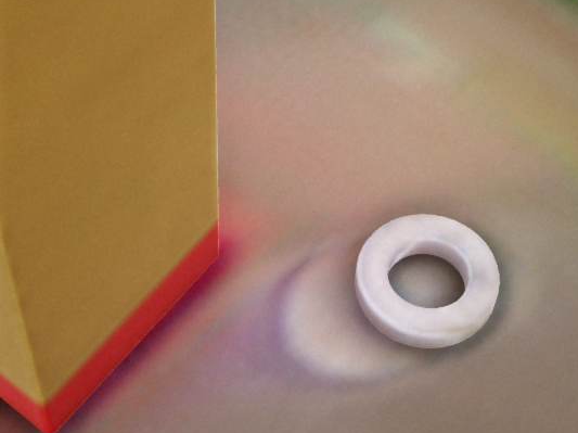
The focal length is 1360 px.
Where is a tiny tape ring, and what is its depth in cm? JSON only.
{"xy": [458, 239], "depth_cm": 34.5}
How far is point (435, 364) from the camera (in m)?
0.335
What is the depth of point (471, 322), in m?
0.332
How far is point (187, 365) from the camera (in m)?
0.330
